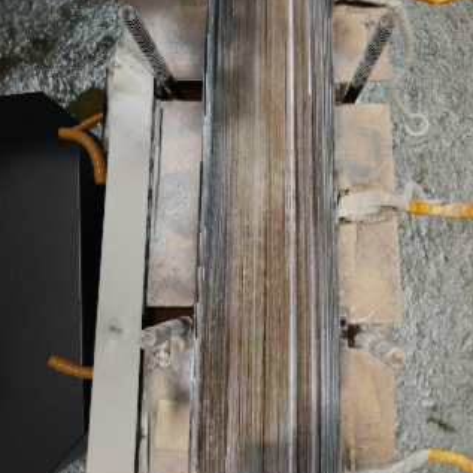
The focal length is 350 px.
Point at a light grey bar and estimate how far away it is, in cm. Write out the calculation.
Location: (123, 196)
Edges: (98, 305), (141, 308)
Size in the image = √((141 − 98)² + (308 − 305)²) = 43 px
Actual size ≈ 3.3 cm
Depth = focal length × actual size ÷ size in the image = 350 × 3.3 ÷ 43 = 26.9 cm
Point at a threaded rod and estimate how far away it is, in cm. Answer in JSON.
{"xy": [375, 345], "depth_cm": 21.0}
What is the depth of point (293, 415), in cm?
19.1
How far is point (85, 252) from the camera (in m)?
0.549
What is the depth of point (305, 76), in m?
0.222
